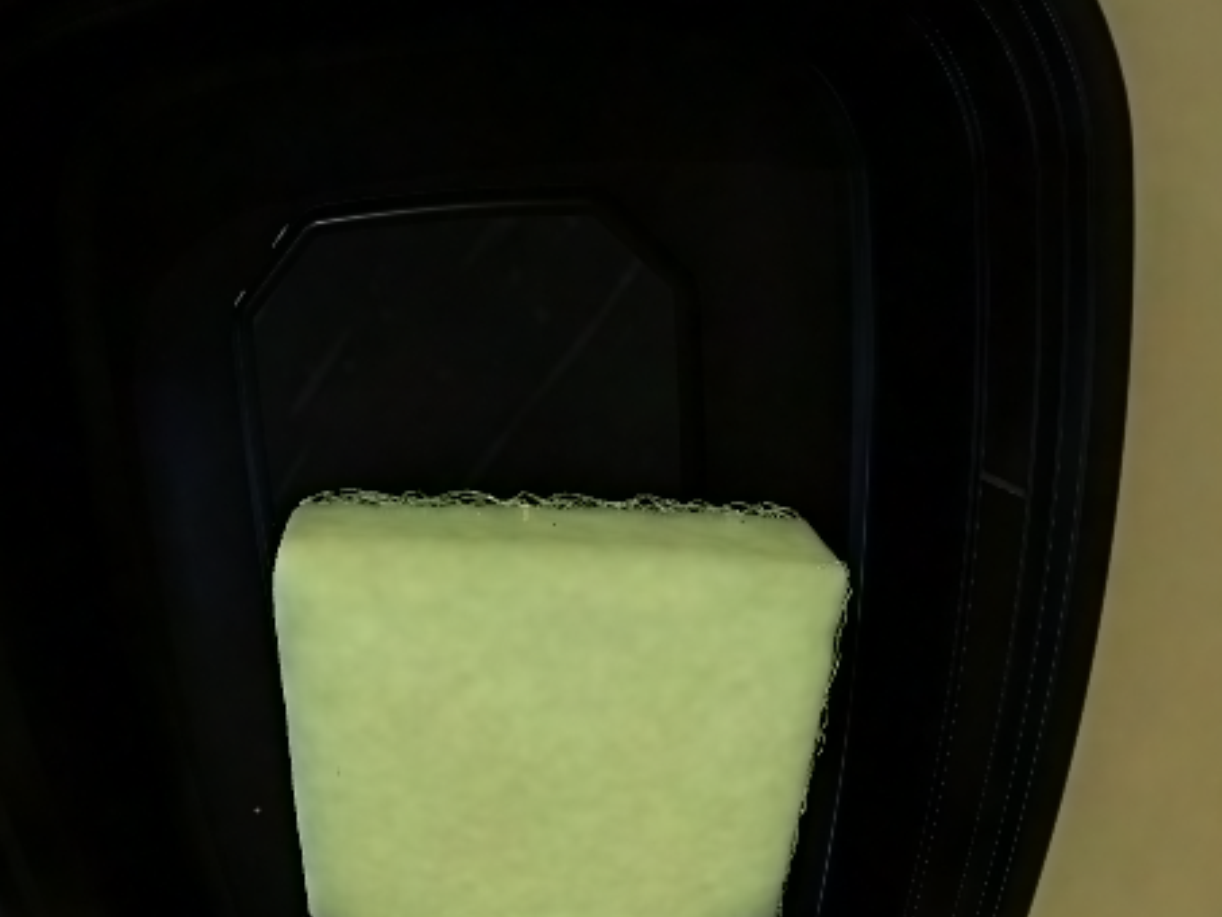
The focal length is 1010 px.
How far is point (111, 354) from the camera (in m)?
0.137
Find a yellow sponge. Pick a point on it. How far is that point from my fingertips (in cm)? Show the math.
Where the fingertips would meet: at (538, 883), depth ≈ 15.6 cm
Yellow sponge: at (575, 904), depth ≈ 12.9 cm
Forward = object depth − fingertip depth = 12.9 − 15.6 = -2.7 cm
Right of the fingertips ≈ 0.5 cm
Down from the fingertips ≈ -0.7 cm
Total distance = √(forward² + right² + down²) = √((-2.7)² + 0.5² + (-0.7)²) = 2.8 cm
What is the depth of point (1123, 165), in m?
0.087
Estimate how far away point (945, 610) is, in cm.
12.5
